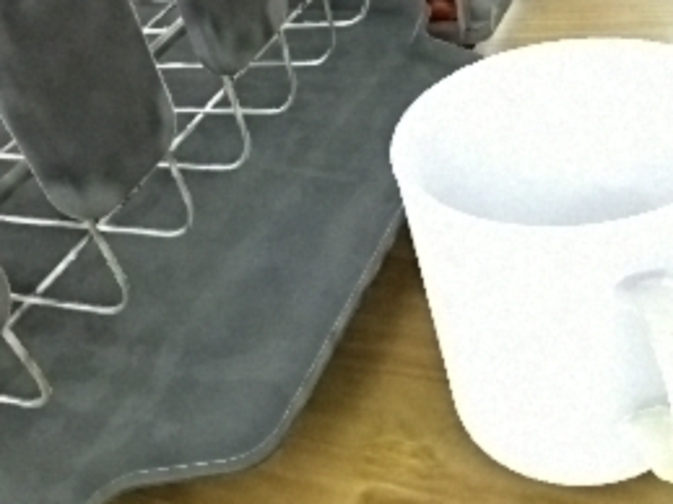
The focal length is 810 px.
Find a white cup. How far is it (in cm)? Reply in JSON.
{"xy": [635, 242], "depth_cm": 13.9}
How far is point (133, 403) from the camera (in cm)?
21.4
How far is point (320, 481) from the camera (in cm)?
21.4
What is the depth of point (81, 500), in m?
0.194
